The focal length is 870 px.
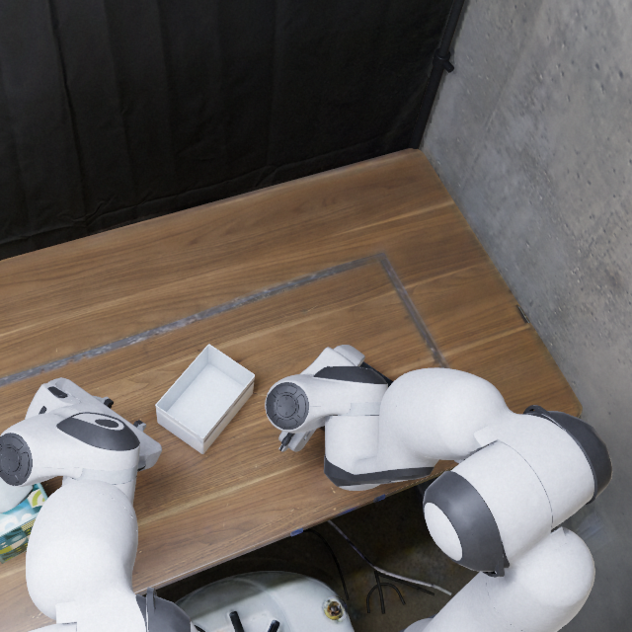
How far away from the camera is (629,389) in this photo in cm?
158.5

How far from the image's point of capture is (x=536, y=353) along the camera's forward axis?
179.4 centimetres

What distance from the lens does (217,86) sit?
5.252 ft

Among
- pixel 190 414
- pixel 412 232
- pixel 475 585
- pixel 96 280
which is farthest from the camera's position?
pixel 412 232

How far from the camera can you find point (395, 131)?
79.39 inches

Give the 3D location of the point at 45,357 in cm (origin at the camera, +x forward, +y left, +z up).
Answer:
(166.5, 52.0, -8.1)

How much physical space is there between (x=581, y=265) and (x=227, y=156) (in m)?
0.737

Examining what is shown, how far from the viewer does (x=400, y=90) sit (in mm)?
1864

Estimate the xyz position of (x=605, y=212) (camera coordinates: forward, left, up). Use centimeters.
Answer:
(150.5, -50.4, 18.0)

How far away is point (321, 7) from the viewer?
1.554 meters

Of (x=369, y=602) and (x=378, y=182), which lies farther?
(x=369, y=602)

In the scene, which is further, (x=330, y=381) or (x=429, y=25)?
(x=429, y=25)

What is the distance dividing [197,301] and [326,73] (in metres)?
0.523

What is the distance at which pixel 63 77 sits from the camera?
1.437 m

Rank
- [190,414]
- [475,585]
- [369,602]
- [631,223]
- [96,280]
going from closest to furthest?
[475,585] < [631,223] < [190,414] < [96,280] < [369,602]

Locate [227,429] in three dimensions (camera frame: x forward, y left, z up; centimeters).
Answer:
(163.4, 16.7, -21.4)

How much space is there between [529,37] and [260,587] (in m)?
1.311

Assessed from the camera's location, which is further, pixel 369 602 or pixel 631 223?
pixel 369 602

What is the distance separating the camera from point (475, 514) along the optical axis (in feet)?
2.874

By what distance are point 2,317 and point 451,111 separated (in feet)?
3.395

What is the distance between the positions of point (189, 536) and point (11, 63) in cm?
84.3

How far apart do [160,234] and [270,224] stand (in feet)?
0.774

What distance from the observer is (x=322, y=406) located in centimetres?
124.4
